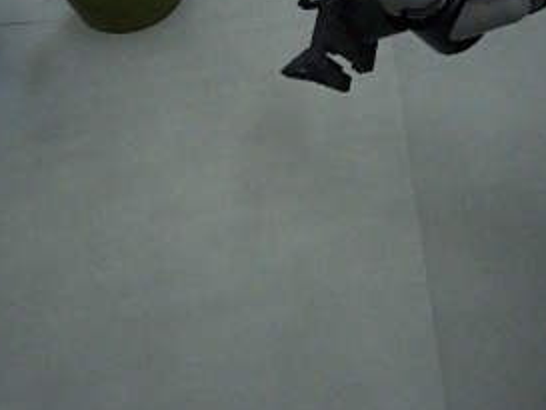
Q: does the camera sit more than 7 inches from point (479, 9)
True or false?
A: True.
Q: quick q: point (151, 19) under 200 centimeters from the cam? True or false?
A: True.
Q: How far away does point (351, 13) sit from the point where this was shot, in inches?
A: About 18.4 inches.
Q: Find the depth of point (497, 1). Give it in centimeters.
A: About 36.3 centimeters.
